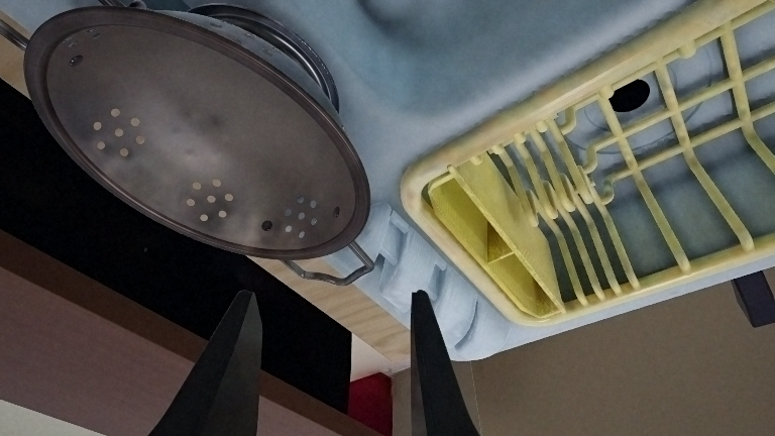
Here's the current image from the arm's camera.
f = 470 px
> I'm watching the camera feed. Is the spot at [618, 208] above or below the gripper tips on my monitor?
In the frame, the spot at [618, 208] is above the gripper tips.
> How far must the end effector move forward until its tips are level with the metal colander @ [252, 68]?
3.6 cm.
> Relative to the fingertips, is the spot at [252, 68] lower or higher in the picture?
The spot at [252, 68] is higher in the picture.
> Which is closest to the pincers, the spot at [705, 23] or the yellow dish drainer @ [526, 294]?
I'd say the spot at [705, 23].
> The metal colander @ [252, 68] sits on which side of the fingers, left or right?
Left, no doubt.
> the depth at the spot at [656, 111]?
Estimated at 22.7 cm.
